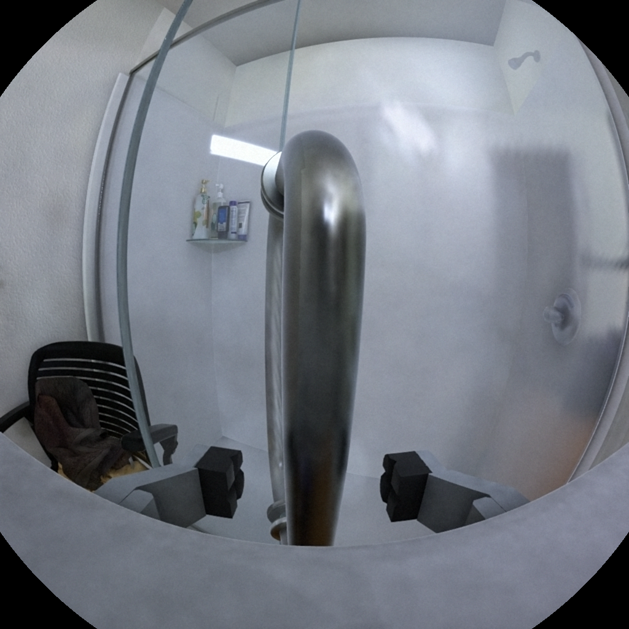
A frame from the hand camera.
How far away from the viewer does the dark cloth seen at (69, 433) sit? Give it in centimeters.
41.6 cm
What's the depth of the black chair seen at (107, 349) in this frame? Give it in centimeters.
56.1 cm
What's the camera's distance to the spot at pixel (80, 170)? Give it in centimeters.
54.7 cm
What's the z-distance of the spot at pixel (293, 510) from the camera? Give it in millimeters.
64 mm
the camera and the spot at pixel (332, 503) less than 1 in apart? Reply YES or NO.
NO
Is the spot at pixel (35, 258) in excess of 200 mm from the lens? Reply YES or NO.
YES
